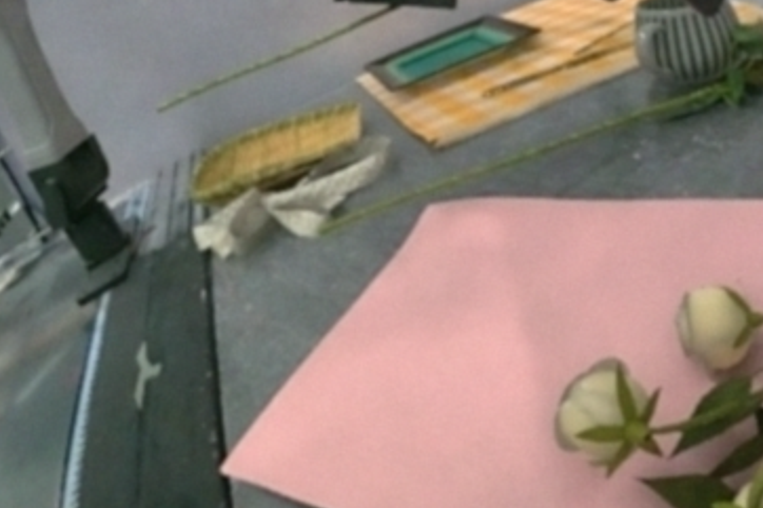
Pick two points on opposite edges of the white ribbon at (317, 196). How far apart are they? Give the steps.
True span ≈ 19.1 cm
Opposite edges: (213, 246), (394, 161)
Apparent span = √((394 − 213)² + (246 − 161)²) = 200 px
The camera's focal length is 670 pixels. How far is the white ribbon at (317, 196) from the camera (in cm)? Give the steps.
Distance = focal length × true span ÷ apparent span = 670 × 19.1 ÷ 200 = 64.0 cm
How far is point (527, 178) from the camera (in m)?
0.522
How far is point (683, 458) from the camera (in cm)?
26.7
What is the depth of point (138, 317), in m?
0.582
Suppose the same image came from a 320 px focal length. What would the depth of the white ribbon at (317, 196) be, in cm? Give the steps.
Distance = focal length × true span ÷ apparent span = 320 × 19.1 ÷ 200 = 30.6 cm
